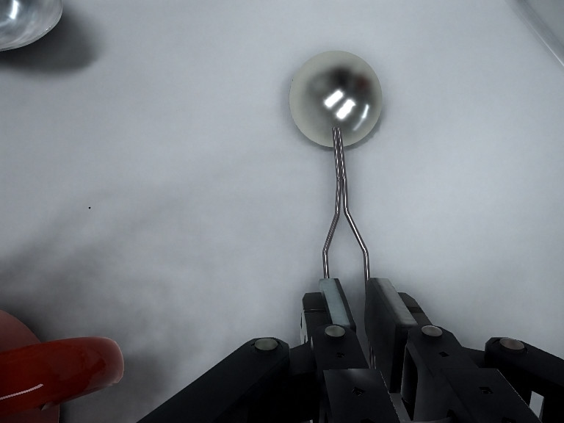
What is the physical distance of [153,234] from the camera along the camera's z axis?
0.179 m

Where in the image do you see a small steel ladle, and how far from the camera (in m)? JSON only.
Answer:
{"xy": [339, 81], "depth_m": 0.193}

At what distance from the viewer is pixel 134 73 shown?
0.199m

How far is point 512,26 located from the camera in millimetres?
214

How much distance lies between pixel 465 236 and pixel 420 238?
0.71 inches

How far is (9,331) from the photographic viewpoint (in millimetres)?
145

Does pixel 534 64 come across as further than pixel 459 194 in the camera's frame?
Yes

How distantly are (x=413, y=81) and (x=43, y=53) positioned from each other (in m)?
0.158

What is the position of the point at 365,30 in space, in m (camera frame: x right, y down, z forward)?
(0.037, -0.081, 0.211)

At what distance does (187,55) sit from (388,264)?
0.122 metres

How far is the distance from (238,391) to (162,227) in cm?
9.2

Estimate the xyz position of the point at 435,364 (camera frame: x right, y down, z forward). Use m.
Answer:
(0.036, 0.036, 0.110)

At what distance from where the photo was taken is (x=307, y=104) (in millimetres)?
193

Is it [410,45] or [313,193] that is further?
[410,45]

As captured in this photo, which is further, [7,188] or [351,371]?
[7,188]

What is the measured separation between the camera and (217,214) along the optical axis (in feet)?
0.597

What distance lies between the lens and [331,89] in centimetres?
19.5

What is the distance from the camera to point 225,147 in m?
0.191
